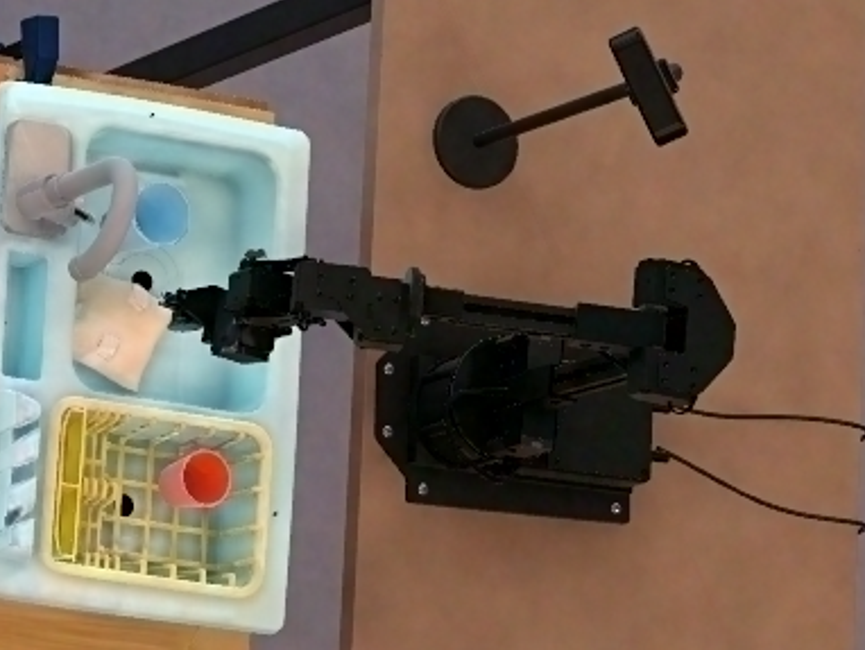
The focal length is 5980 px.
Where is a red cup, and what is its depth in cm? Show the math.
Position in the image: (182, 481)
Opposite edges: (159, 479), (230, 479)
Size in the image = 230 - 159 = 71 px
Real size ≈ 5.5 cm
Distance = focal length · real size / size in the image = 5980 · 5.5 / 71 = 463.2 cm
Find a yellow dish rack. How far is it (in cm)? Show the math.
Position in the image: (60, 465)
Opposite edges: (144, 586), (169, 410)
Size in the image = √((169 - 144)² + (586 - 410)²) = 178 px
Real size ≈ 13.5 cm
Distance = focal length · real size / size in the image = 5980 · 13.5 / 178 = 453.5 cm
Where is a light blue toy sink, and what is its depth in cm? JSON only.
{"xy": [60, 166], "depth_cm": 448.1}
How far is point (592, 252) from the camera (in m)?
4.839
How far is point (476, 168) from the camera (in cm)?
478.7
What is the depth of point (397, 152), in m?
4.764
